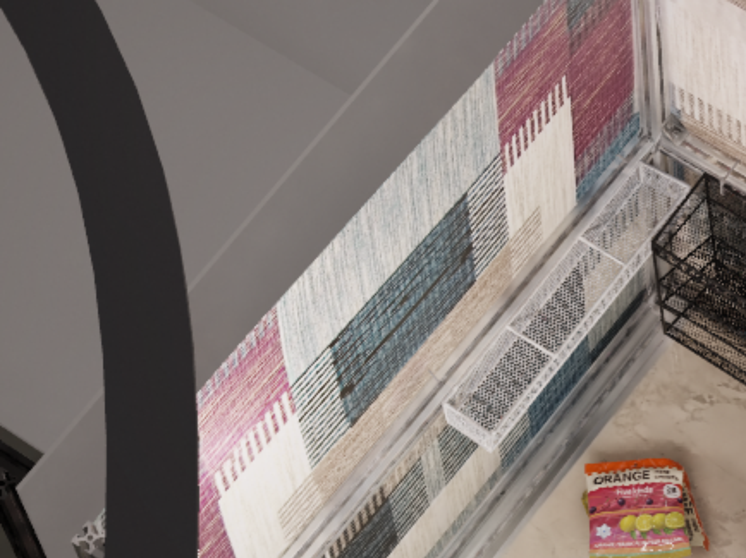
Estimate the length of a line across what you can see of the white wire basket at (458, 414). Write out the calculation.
Physical span ≈ 9.5 cm
Edge pixels: (539, 281), (594, 324)
Span in pixels = sqrt((594 - 539)^2 + (324 - 281)^2) = 70 px
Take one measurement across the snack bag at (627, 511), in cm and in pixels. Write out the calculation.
Physical span ≈ 12.6 cm
Edge pixels: (589, 515), (683, 507)
Span in pixels = sqrt((683 - 589)^2 + (515 - 507)^2) = 94 px
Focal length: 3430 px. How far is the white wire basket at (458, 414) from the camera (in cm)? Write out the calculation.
Depth = focal length * physical span / span in pixels = 3430 * 9.5 / 70 = 465.5 cm
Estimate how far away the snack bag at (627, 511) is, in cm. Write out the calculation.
Depth = focal length * physical span / span in pixels = 3430 * 12.6 / 94 = 459.8 cm
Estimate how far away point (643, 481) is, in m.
4.588
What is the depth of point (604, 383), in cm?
479.5
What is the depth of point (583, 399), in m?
4.786
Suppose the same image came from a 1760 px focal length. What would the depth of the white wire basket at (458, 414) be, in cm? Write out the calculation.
Depth = focal length * physical span / span in pixels = 1760 * 9.5 / 70 = 238.9 cm
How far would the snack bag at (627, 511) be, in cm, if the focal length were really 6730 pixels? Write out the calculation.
Depth = focal length * physical span / span in pixels = 6730 * 12.6 / 94 = 902.1 cm
